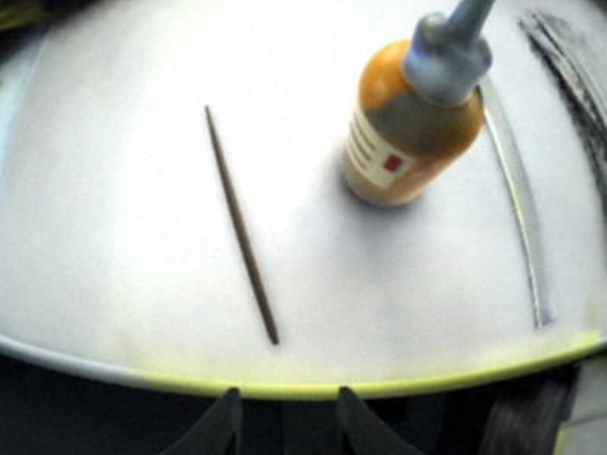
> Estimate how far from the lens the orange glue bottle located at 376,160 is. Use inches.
6.0
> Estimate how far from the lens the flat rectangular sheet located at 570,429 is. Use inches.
10.4
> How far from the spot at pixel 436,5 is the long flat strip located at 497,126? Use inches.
6.4
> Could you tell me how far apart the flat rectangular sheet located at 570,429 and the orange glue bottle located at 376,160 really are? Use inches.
21.1
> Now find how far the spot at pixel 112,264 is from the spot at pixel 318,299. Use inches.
6.3
